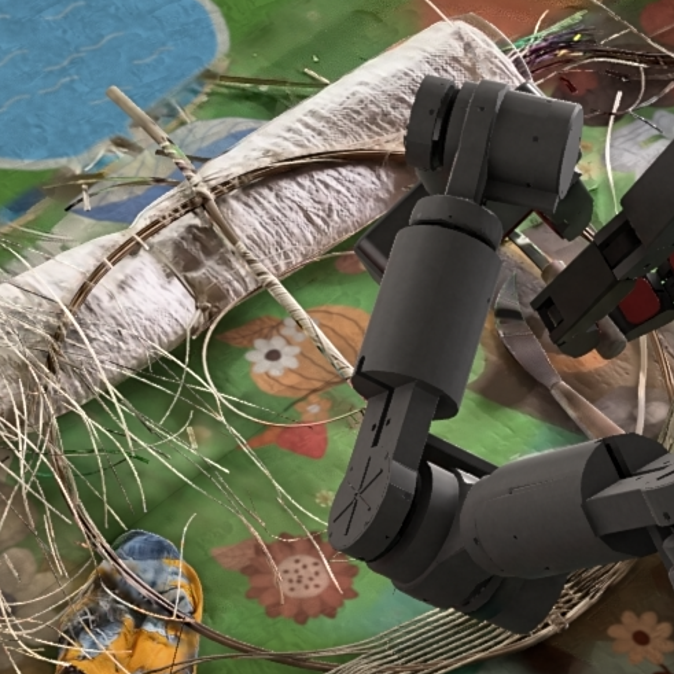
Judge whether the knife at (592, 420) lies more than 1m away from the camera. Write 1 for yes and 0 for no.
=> 1
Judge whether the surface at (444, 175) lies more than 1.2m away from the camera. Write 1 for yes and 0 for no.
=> 1
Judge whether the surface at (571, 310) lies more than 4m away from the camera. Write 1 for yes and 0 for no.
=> 0
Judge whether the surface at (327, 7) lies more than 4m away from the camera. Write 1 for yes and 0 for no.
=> 0
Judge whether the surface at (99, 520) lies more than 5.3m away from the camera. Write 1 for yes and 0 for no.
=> 0
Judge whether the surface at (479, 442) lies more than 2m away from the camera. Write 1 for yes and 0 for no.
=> 1
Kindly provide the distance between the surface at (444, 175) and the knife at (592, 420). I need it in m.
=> 0.63m
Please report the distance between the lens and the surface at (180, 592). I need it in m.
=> 2.73m
